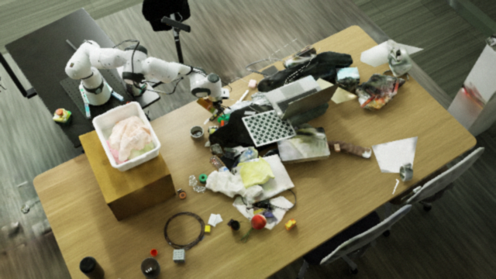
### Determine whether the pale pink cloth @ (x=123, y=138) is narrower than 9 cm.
Nope

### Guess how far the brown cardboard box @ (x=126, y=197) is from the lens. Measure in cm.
240 cm

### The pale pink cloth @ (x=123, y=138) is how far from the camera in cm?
243 cm

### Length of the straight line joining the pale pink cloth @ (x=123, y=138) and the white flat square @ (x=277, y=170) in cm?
89 cm

